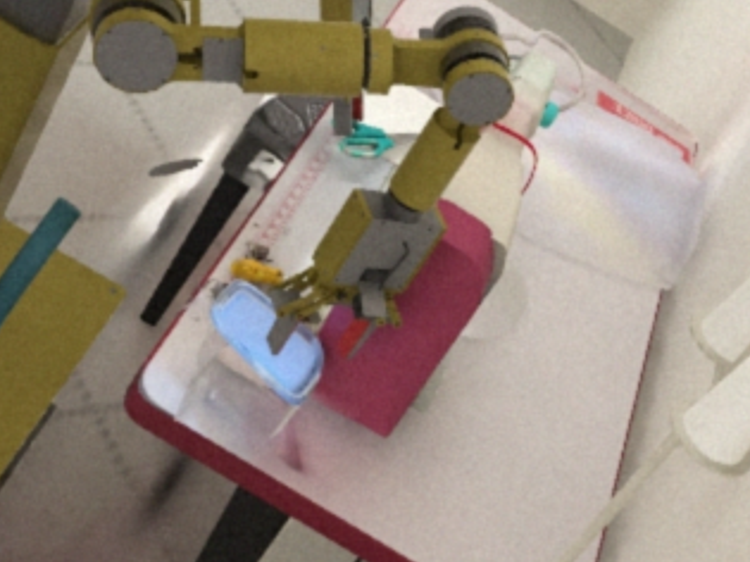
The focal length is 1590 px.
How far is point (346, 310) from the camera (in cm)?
168.4
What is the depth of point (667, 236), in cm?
234.9
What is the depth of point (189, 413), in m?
1.626
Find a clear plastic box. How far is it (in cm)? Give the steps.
Pixel: (239, 396)
Edge pixels: (200, 343), (283, 424)
Size in the image = √((283 − 200)² + (424 − 343)²) = 116 px
Physical size ≈ 12.6 cm
Depth = focal length × physical size / size in the image = 1590 × 12.6 / 116 = 172.7 cm
